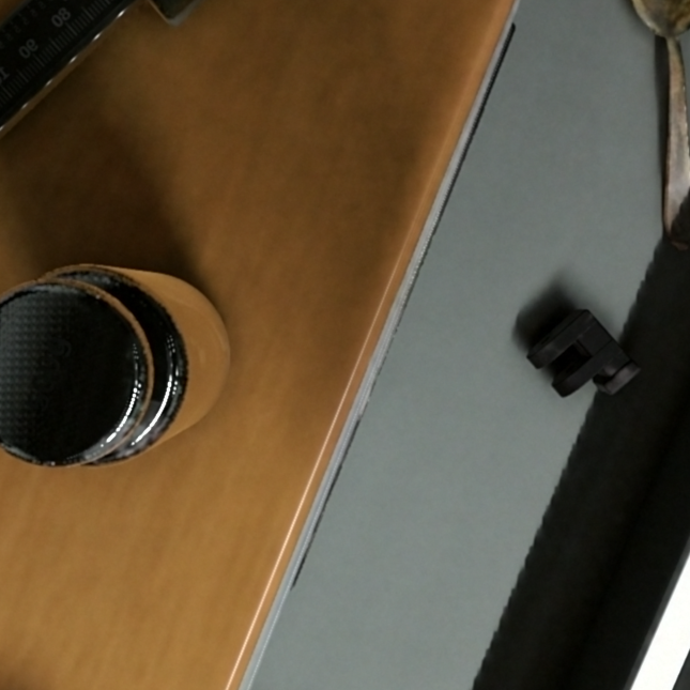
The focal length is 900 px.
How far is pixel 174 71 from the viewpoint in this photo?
8.11 inches

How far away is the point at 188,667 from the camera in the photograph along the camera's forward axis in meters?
0.21

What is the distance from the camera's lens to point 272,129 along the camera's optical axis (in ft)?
0.67

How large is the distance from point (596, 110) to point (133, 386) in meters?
0.35

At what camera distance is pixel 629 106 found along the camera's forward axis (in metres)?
0.43

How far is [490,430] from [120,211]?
0.910 ft

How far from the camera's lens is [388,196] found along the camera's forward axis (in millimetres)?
204

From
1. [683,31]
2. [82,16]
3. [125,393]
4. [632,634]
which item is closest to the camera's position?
[125,393]

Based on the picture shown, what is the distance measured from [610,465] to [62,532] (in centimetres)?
30.4

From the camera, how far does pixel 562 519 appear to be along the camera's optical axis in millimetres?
445

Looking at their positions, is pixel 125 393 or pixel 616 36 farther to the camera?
pixel 616 36

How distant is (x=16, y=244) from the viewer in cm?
21.0

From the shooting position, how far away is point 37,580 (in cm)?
21.3

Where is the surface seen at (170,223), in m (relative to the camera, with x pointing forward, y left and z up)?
(0.208, 0.040, 0.028)

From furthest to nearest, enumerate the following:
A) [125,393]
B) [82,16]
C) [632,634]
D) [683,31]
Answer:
[683,31] → [632,634] → [82,16] → [125,393]

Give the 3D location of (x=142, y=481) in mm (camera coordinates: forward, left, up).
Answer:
(211, 47, -32)

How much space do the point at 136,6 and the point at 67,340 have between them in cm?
9.3

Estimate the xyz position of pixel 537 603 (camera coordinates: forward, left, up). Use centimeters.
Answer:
(44.7, -9.7, -13.0)

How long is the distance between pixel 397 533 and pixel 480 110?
0.23 meters

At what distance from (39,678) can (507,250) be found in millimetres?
301

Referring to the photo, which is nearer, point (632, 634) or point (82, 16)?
point (82, 16)

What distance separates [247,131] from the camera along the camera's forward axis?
0.21 metres

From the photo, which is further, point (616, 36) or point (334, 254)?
point (616, 36)
